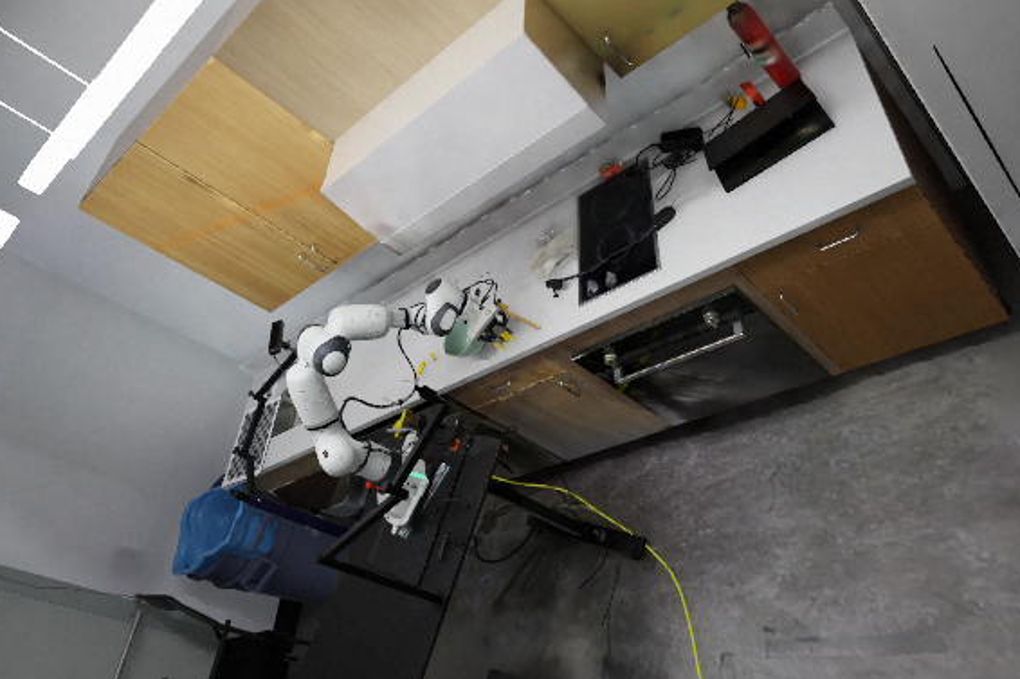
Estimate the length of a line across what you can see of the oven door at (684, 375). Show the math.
Real size ~ 60.0 cm
Edges: (625, 395), (792, 340)
Size in the image = sqrt((792 - 625)**2 + (395 - 340)**2) = 176 px
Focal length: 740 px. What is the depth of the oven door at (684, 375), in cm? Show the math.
Depth = focal length * real size / size in the image = 740 * 60.0 / 176 = 252.3 cm
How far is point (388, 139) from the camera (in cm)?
187.2
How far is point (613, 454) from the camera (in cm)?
310.7
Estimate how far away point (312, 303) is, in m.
3.424
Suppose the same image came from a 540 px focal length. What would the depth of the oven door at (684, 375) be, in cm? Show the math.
Depth = focal length * real size / size in the image = 540 * 60.0 / 176 = 184.1 cm
